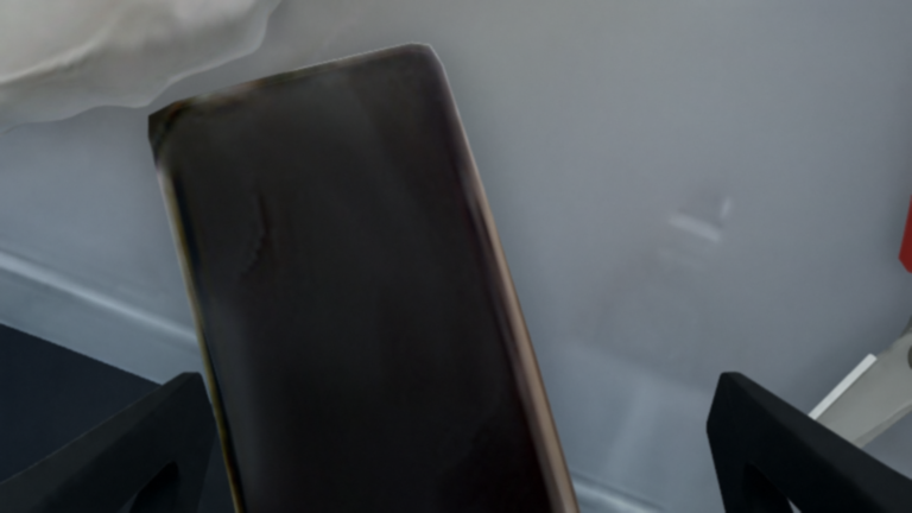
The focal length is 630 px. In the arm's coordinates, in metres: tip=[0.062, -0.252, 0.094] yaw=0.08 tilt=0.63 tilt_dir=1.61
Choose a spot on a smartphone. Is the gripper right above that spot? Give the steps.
Smartphone: pixel (299, 283)
Spot straight below the gripper: (456, 376)
Gap right in the image ≈ -0.034 m
Gap up in the image ≈ 0.021 m
Image right, in the arm's axes = (cos(yaw), sin(yaw)) = (cos(0.08), sin(0.08)) = (0.997, 0.080)
Image up, in the arm's axes = (-sin(yaw), cos(yaw)) = (-0.080, 0.997)
Move = gap right * image right + gap up * image up = -0.034 * (0.997, 0.080) + 0.021 * (-0.080, 0.997) = (-0.036, 0.018) m
New position = tip + move = (0.062, -0.252) + (-0.036, 0.018) = (0.026, -0.234) m
Distance to move = sqrt((-0.036)^2 + 0.018^2) = 0.040 m
Lined up (within 0.02 m)? 0.040 >= 0.02, so no
